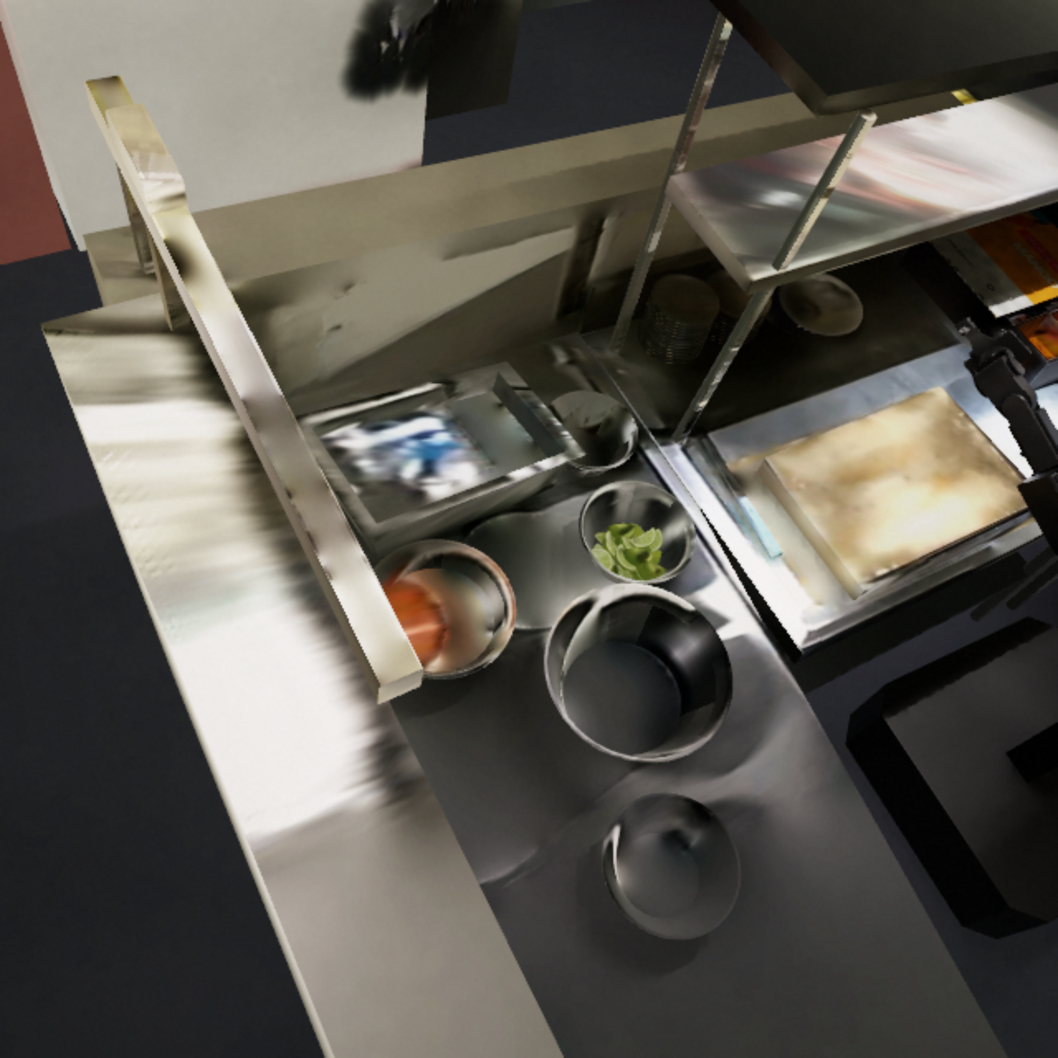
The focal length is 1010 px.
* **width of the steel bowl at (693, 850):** 0.2 m
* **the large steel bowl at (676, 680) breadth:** 0.3 m
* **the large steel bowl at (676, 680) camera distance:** 1.6 m
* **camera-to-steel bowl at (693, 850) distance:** 1.5 m
